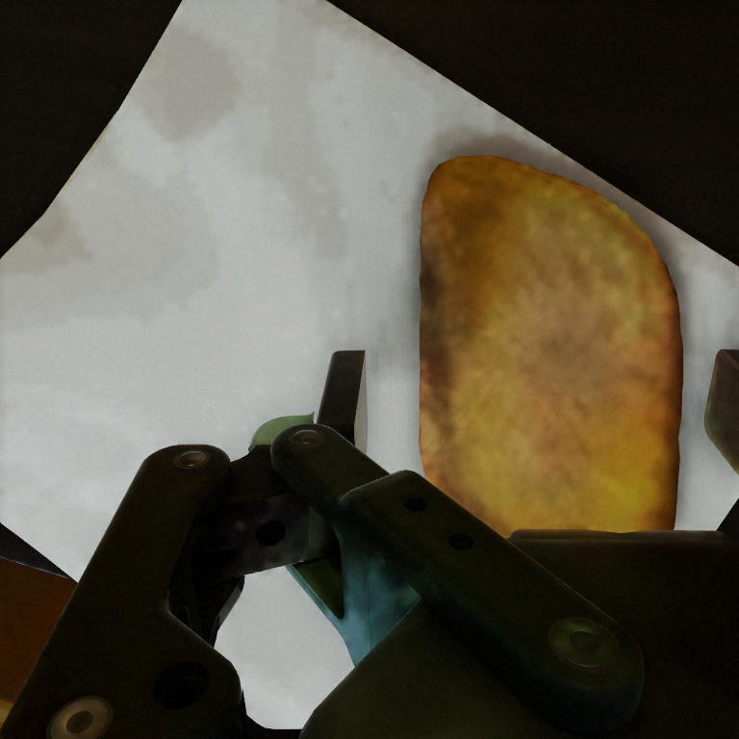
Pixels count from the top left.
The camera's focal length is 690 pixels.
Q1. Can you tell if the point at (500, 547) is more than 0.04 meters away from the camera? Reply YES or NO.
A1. YES

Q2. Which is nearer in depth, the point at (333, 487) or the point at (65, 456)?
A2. the point at (333, 487)

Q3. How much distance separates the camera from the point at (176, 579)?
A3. approx. 0.090 meters

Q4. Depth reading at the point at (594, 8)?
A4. approx. 0.170 meters

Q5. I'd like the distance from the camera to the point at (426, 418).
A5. approx. 0.167 meters

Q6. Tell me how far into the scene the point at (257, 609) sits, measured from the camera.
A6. approx. 0.175 meters

